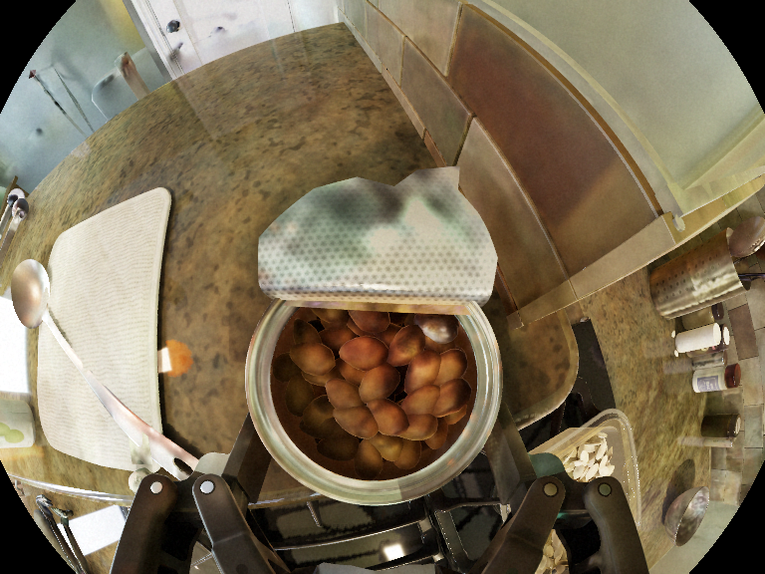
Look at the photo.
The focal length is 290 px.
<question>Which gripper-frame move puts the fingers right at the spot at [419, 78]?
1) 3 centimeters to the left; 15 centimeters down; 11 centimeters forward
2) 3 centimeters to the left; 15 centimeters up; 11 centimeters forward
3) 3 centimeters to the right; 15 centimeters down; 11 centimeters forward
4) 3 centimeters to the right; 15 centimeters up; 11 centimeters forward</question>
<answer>4</answer>
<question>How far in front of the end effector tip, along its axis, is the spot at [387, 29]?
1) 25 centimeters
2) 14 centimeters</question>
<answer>2</answer>
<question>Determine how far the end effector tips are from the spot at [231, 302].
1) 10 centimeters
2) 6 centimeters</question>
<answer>1</answer>
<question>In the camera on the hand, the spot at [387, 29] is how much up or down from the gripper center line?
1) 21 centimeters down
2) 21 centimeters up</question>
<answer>2</answer>
